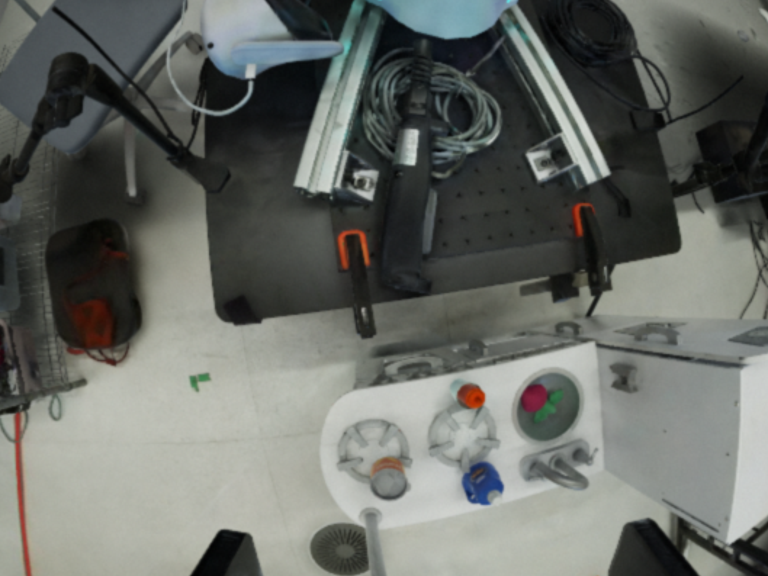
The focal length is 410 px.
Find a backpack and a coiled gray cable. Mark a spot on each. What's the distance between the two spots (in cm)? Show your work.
Backpack: pixel (102, 263), depth ≈ 92.4 cm
Coiled gray cable: pixel (478, 102), depth ≈ 42.2 cm
Gap in the image plane ≈ 97.1 cm
Depth gap = 92.4 - 42.2 = 50.2 cm
Distance = √(gap in the image plane² + depth gap²) = √(97.1² + 50.2²) = 109.3 cm
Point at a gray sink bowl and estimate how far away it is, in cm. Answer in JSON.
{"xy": [566, 408], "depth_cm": 78.9}
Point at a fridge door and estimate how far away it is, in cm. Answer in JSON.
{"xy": [720, 335], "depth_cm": 54.6}
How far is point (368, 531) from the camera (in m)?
0.615
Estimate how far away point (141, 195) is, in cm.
105.5
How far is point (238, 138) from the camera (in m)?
0.419
